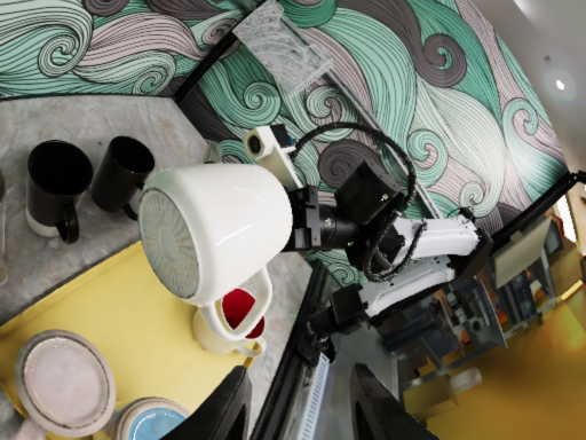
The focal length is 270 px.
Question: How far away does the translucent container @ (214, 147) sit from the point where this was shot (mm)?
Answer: The camera is 670 millimetres from the translucent container @ (214, 147).

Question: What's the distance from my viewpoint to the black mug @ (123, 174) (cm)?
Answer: Depth: 31.8 centimetres.

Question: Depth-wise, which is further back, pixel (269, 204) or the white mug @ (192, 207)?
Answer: My answer is pixel (269, 204).

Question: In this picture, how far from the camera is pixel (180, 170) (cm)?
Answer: It's about 14.8 centimetres away.

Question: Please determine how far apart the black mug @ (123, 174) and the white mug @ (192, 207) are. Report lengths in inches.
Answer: Looks like 10.5 inches.

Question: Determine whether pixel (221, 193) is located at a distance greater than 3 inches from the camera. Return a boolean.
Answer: True

